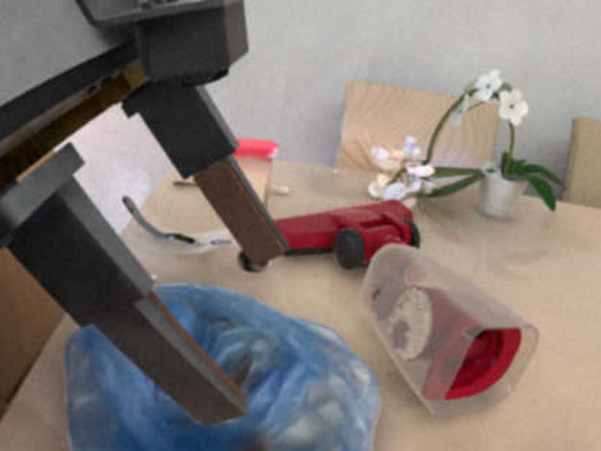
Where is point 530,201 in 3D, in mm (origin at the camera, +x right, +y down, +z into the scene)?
(483, -56, 975)

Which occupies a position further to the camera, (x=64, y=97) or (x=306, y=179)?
(x=306, y=179)

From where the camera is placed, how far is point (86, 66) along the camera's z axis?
0.353ft

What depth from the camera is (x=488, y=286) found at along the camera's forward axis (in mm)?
665

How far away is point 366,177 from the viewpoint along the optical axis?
3.228ft

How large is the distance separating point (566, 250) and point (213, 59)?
836 millimetres

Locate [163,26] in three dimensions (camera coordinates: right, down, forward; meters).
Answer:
(-0.035, -0.050, 0.116)

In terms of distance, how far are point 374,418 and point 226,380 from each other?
0.312 m

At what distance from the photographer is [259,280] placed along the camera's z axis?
0.633 m

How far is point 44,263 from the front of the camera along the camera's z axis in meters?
0.110

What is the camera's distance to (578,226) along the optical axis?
0.895m

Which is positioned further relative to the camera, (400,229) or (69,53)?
(400,229)

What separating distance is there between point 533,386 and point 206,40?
514 millimetres

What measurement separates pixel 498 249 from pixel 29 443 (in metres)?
0.712

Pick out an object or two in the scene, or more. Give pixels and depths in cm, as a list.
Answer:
- potted white orchid (494, 189): 85.2 cm

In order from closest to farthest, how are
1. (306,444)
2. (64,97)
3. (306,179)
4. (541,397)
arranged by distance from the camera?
(64,97), (306,444), (541,397), (306,179)

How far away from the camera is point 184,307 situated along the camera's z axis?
0.495 metres

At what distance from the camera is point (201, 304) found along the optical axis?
50.5cm
